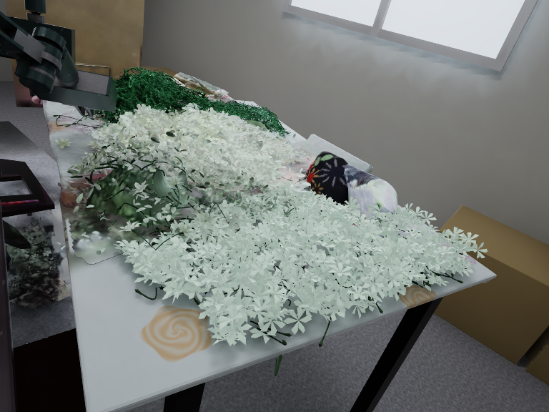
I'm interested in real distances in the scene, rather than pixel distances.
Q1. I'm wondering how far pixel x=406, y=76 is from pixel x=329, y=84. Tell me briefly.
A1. 54 cm

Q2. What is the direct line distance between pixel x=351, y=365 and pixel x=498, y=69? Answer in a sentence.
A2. It's about 166 cm.

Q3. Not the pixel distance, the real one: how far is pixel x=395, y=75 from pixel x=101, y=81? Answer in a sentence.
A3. They're about 196 cm apart.

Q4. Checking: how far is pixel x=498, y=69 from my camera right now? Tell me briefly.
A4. 188 cm, roughly.

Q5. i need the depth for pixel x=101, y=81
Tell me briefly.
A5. Estimated at 73 cm.

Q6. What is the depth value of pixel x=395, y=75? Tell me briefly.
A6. Approximately 224 cm.

